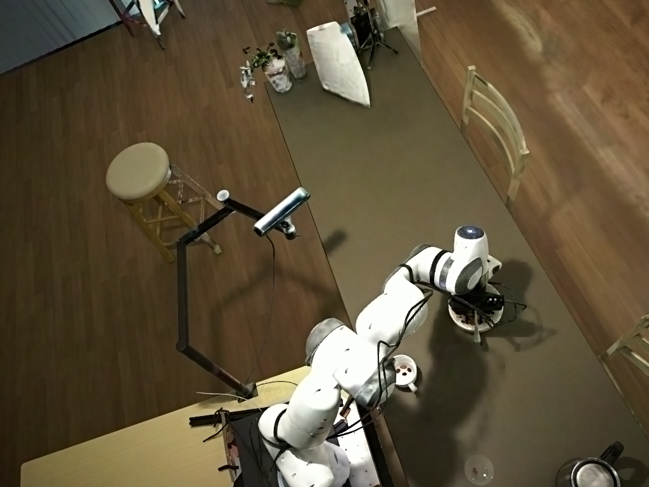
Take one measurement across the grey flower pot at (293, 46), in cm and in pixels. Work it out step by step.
Actual size ≈ 23.5 cm
Edges: (282, 29), (306, 77)
Size in pixels = √((306 − 282)² + (77 − 29)²) = 54 px
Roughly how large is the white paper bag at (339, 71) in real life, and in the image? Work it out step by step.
Actual size ≈ 33.7 cm
Edges: (325, 23), (348, 101)
Size in pixels = √((348 − 325)² + (101 − 23)²) = 81 px
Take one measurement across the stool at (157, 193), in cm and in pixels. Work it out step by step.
Actual size ≈ 34.8 cm
Edges: (135, 218), (180, 170)
Size in pixels = √((180 − 135)² + (218 − 170)²) = 66 px
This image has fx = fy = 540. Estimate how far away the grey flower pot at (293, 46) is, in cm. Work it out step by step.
Distance from the camera = focal length × actual size ÷ size in pixels = 540 × 23.5 ÷ 54 = 235.0 cm
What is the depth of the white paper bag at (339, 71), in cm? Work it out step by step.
Distance from the camera = focal length × actual size ÷ size in pixels = 540 × 33.7 ÷ 81 = 224.7 cm
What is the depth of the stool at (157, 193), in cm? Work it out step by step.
Distance from the camera = focal length × actual size ÷ size in pixels = 540 × 34.8 ÷ 66 = 284.7 cm
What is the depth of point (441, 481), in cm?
152.7
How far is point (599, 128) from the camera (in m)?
2.963
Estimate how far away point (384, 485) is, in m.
2.315
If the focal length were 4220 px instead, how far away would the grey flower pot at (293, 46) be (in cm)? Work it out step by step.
Distance from the camera = focal length × actual size ÷ size in pixels = 4220 × 23.5 ÷ 54 = 1836.5 cm
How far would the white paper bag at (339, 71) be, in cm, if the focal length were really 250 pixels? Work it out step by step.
Distance from the camera = focal length × actual size ÷ size in pixels = 250 × 33.7 ÷ 81 = 104.0 cm
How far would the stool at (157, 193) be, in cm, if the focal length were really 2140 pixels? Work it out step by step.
Distance from the camera = focal length × actual size ÷ size in pixels = 2140 × 34.8 ÷ 66 = 1128.4 cm
